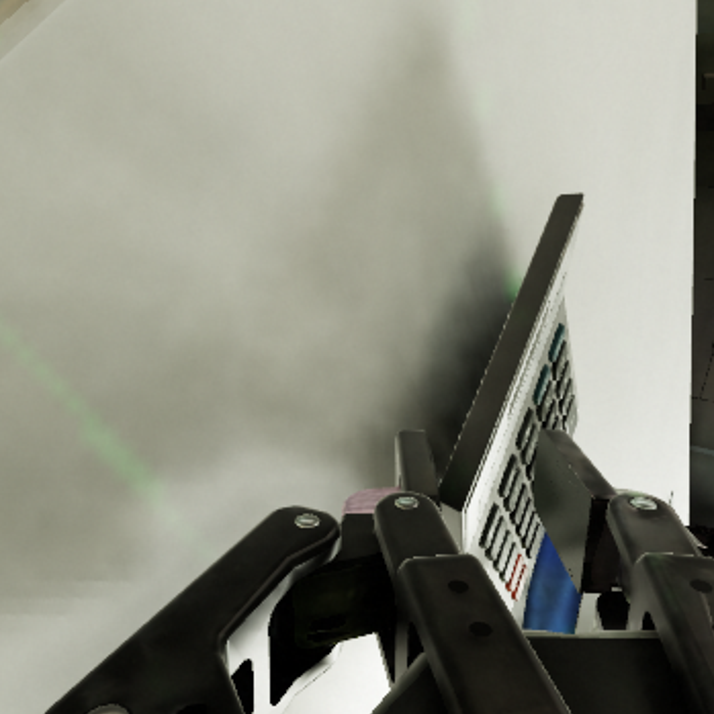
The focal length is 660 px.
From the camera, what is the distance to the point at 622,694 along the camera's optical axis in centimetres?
8.2

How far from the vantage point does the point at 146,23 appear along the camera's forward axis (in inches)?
3.76

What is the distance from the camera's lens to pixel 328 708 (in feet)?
0.57

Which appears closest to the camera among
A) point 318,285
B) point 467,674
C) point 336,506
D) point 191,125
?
point 467,674

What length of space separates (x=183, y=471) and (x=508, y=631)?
0.201ft

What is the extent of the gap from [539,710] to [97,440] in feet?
0.23

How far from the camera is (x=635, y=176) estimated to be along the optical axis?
0.36 meters

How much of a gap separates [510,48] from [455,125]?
0.04 meters

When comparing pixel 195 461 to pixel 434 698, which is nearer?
pixel 434 698

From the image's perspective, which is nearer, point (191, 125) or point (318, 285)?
point (191, 125)

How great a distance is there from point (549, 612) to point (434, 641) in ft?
0.84

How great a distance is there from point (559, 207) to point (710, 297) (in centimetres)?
190.3

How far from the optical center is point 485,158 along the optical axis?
19.8cm

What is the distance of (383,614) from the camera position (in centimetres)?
11.9

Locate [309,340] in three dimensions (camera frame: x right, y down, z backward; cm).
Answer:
(-1.0, -0.3, -14.1)

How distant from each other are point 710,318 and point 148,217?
1.97 metres

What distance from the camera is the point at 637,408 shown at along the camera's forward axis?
0.49m

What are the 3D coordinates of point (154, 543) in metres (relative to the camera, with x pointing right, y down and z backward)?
(-0.035, 0.032, -0.114)

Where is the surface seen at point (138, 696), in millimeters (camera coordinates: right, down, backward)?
(-26, 40, -79)

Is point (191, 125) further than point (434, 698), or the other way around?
point (191, 125)

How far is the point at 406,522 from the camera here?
0.12 metres

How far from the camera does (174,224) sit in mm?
106

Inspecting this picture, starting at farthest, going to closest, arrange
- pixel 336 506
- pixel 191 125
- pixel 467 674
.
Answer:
pixel 336 506
pixel 191 125
pixel 467 674
